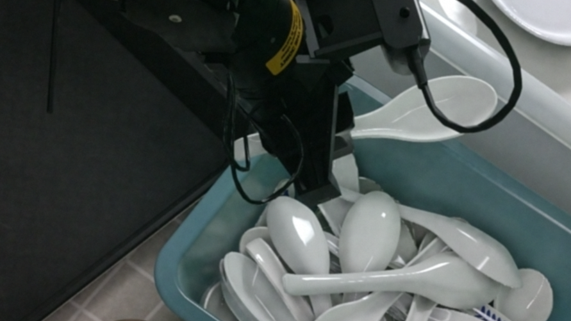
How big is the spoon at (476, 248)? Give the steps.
Physical size ≈ 8.3 cm
Edge pixels: (418, 209), (521, 278)
Size in pixels = √((521 - 418)² + (278 - 209)²) = 124 px
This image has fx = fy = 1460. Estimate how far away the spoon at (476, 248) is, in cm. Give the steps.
Distance = focal length × physical size / size in pixels = 1460 × 8.3 / 124 = 97.7 cm
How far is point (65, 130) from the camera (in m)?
1.018
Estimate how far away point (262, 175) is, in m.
0.963
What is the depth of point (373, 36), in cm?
76.2
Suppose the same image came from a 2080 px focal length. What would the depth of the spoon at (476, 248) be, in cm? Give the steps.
Distance = focal length × physical size / size in pixels = 2080 × 8.3 / 124 = 139.2 cm
